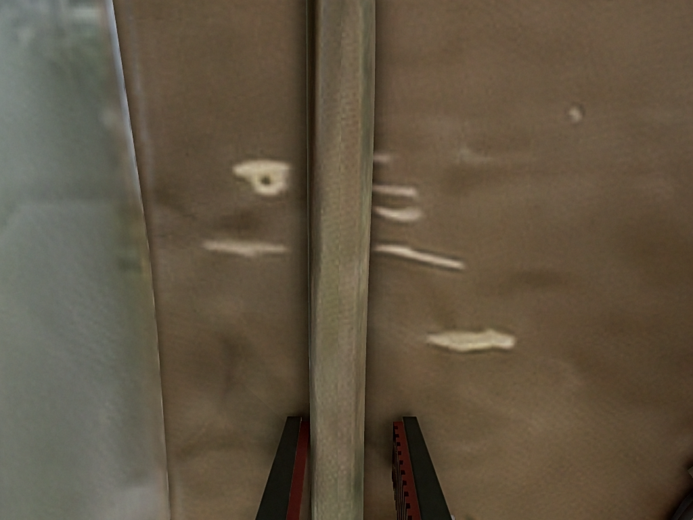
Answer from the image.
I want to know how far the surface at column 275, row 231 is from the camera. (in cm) The depth is 15.2 centimetres.
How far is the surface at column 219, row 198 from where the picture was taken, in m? 0.150 metres or so.
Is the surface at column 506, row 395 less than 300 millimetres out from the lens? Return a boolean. true
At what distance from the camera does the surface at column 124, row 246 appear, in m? Estimated at 0.149 metres.
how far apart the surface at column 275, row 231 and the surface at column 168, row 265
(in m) Approximately 0.034 metres.
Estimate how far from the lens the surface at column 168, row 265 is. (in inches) The camera is 6.0 inches from the surface at column 168, row 265.
